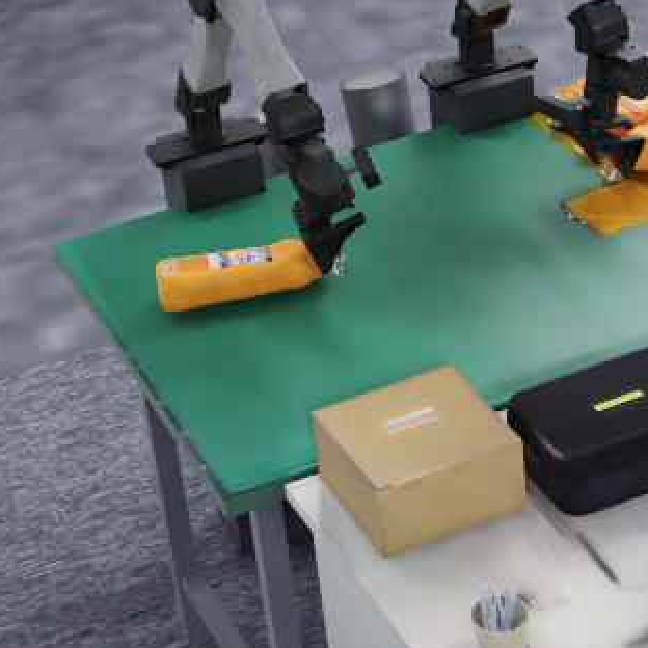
**Question:** the depth at the brown cardboard box at (368, 443) (feet)?
**Answer:** I'd estimate 9.9 ft.

**Question:** Taking point (403, 482) as the reference, how far behind it is the orange bottle at (194, 271) in depth (feet)?
**Answer:** by 1.8 ft

**Question:** So which is further, point (304, 460) or point (491, 109)?
**Answer:** The farther one is point (491, 109).

